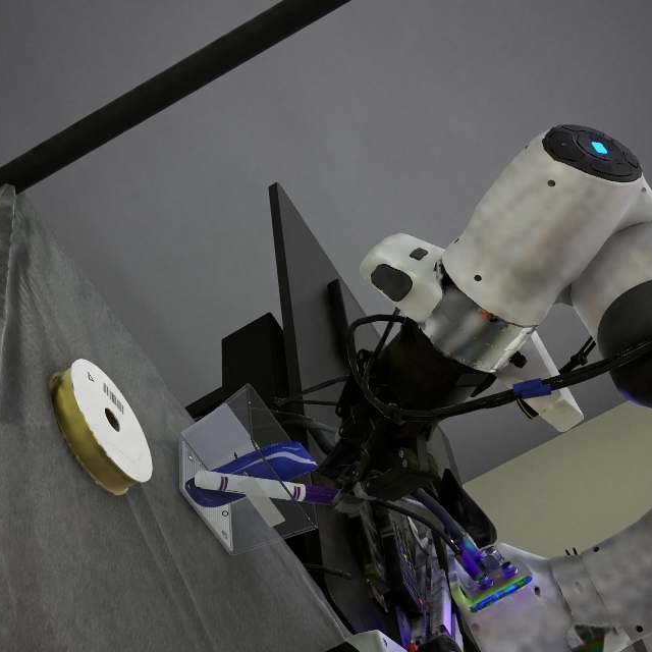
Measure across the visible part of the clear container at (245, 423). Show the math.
Actual span ≈ 12.3 cm
Edge pixels: (201, 418), (288, 537)
Span in the image = √((288 - 201)² + (537 - 418)²) = 147 px
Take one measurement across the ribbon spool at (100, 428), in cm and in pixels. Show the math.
Actual span ≈ 9.3 cm
Edge pixels: (66, 370), (133, 484)
Span in the image = √((133 - 66)² + (484 - 370)²) = 132 px
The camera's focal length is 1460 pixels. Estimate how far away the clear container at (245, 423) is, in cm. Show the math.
Distance = focal length × actual span / span in the image = 1460 × 12.3 / 147 = 122.2 cm
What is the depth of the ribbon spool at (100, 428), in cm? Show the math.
Distance = focal length × actual span / span in the image = 1460 × 9.3 / 132 = 102.9 cm
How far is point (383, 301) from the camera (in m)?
3.161
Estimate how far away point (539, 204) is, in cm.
99.5
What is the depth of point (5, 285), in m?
1.038
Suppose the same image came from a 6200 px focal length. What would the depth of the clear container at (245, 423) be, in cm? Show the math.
Distance = focal length × actual span / span in the image = 6200 × 12.3 / 147 = 518.8 cm
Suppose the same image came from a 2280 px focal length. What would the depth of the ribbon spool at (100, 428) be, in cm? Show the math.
Distance = focal length × actual span / span in the image = 2280 × 9.3 / 132 = 160.6 cm
